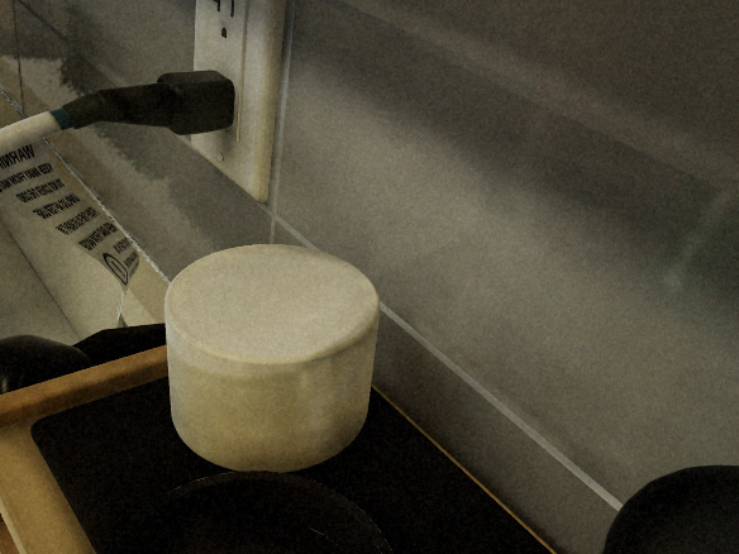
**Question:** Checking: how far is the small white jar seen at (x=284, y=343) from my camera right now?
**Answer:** 19.7 cm

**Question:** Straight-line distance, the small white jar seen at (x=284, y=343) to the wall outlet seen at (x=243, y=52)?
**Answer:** 17.0 cm

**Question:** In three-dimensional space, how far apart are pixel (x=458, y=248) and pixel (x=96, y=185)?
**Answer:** 37.4 cm

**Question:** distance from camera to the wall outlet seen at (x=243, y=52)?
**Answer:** 31.8 cm

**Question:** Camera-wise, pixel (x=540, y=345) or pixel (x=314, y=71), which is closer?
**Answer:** pixel (x=540, y=345)

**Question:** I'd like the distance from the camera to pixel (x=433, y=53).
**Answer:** 23.6 cm

